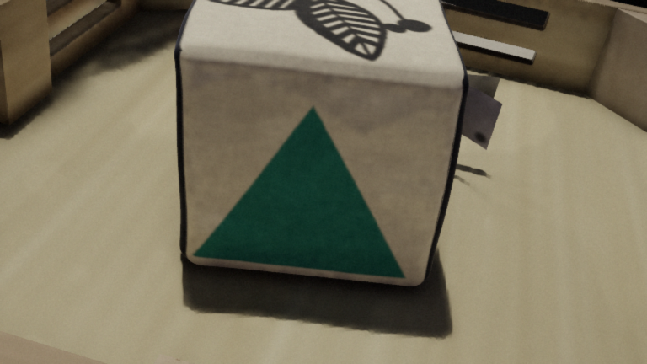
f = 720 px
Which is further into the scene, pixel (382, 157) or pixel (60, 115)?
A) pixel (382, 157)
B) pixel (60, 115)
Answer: B
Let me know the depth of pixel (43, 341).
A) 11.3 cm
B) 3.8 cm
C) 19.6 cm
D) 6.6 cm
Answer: C
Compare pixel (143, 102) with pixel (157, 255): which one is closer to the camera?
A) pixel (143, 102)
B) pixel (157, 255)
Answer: B
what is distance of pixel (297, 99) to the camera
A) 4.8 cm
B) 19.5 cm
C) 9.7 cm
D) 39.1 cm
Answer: B
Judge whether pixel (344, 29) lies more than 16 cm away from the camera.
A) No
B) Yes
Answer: B
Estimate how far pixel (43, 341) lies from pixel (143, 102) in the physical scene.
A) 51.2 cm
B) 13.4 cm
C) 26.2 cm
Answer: B
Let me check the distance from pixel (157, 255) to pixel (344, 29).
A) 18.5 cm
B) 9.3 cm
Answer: B
